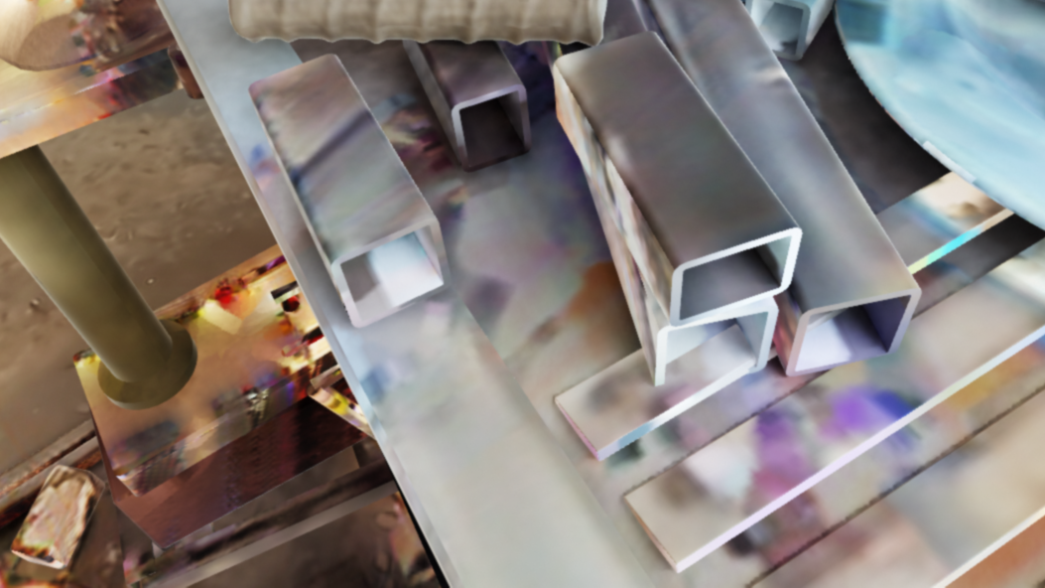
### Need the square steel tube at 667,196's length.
6.4 cm

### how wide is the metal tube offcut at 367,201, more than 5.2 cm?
No

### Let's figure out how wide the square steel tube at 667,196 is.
2.9 cm

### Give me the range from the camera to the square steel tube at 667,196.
16.5 cm

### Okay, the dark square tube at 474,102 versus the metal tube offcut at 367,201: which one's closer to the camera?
The metal tube offcut

